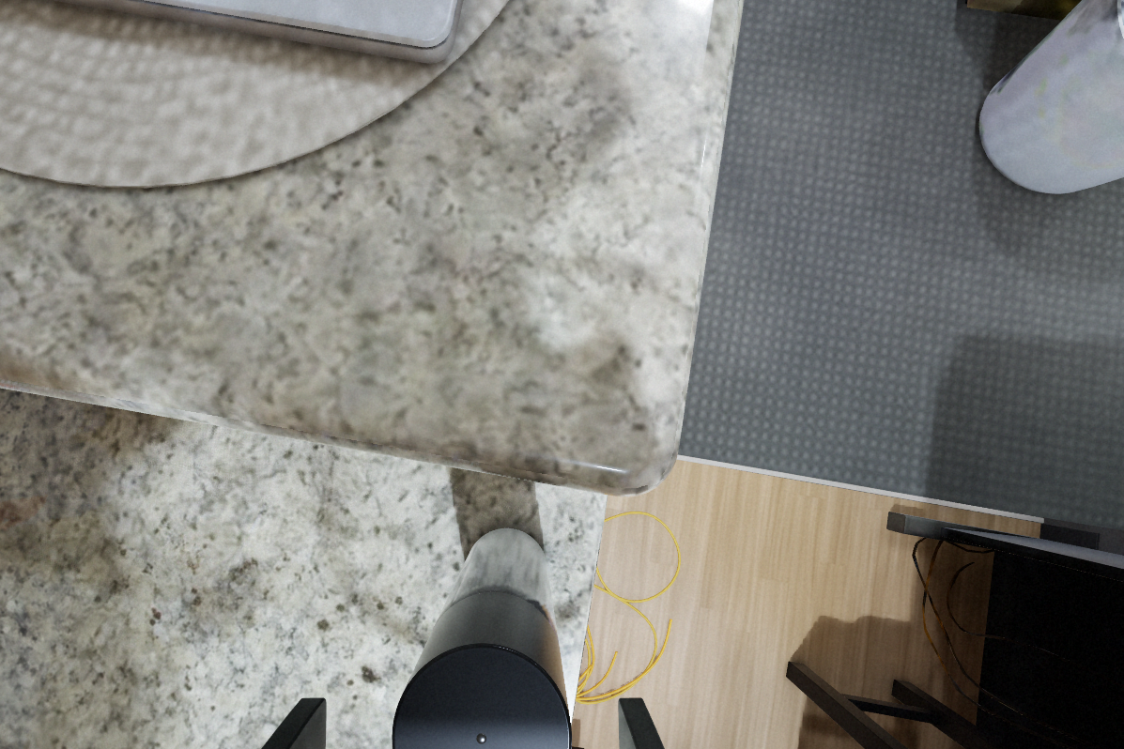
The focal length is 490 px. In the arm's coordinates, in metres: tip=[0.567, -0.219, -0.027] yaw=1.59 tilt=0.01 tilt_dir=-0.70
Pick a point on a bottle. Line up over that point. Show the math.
Bottle: pixel (484, 570)
Where the gripper would land: (481, 689)
Gap right in the picture: about -0.003 m
Gap up in the picture: about 0.028 m
Picture right, in the arm's axes = (cos(yaw), sin(yaw)) = (cos(1.59), sin(1.59)) = (-0.019, 1.000)
Picture up, in the arm's axes = (-sin(yaw), cos(yaw)) = (-1.000, -0.019)
Move = gap right * picture right + gap up * picture up = -0.003 * (-0.019, 1.000) + 0.028 * (-1.000, -0.019) = (-0.028, -0.004) m
Target = tip + move = (0.567, -0.219) + (-0.028, -0.004) = (0.539, -0.223) m
Distance to move = sqrt((-0.028)^2 + (-0.004)^2) = 0.028 m
Lined up already (within 0.02 m)? 0.028 >= 0.02, so no
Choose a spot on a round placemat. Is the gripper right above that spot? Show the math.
Round placemat: pixel (240, 108)
Where the gripper would land: (481, 689)
Gap right in the picture: about -0.108 m
Gap up in the picture: about 0.227 m
Picture right, in the arm's axes = (cos(yaw), sin(yaw)) = (cos(1.59), sin(1.59)) = (-0.019, 1.000)
Picture up, in the arm's axes = (-sin(yaw), cos(yaw)) = (-1.000, -0.019)
Move = gap right * picture right + gap up * picture up = -0.108 * (-0.019, 1.000) + 0.227 * (-1.000, -0.019) = (-0.225, -0.112) m
Target = tip + move = (0.567, -0.219) + (-0.225, -0.112) = (0.342, -0.331) m
Distance to move = sqrt((-0.225)^2 + (-0.112)^2) = 0.251 m
Lined up (within 0.02 m)? 0.251 >= 0.02, so no
